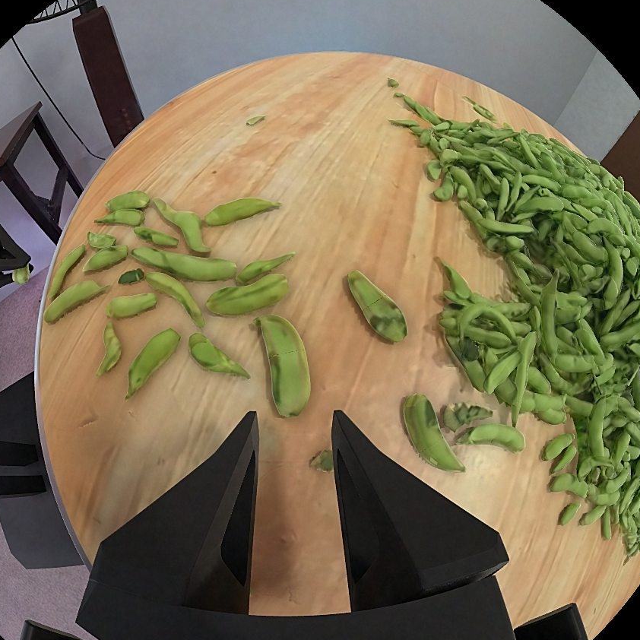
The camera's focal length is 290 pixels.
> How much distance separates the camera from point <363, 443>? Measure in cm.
About 7.6 cm.
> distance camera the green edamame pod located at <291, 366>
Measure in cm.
About 14.9 cm.
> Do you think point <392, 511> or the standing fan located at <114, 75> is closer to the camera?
Point <392, 511>.
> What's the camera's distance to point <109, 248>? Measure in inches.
About 6.7 in.
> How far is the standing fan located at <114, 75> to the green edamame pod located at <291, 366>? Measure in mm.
About 768 mm.
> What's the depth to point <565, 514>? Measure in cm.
About 12.6 cm.
